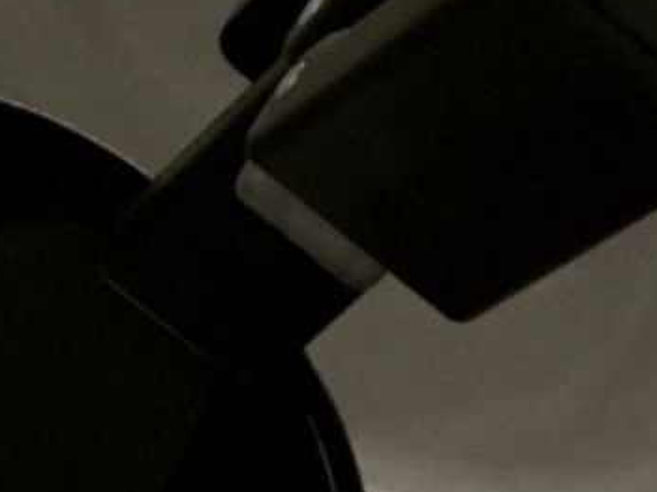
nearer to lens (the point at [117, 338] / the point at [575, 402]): the point at [117, 338]
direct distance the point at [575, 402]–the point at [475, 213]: 22.7 centimetres
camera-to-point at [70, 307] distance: 59.0 centimetres
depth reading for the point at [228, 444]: 58.5 centimetres
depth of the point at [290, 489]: 57.9 centimetres
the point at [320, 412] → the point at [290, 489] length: 0.9 centimetres
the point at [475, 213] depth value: 50.0 centimetres
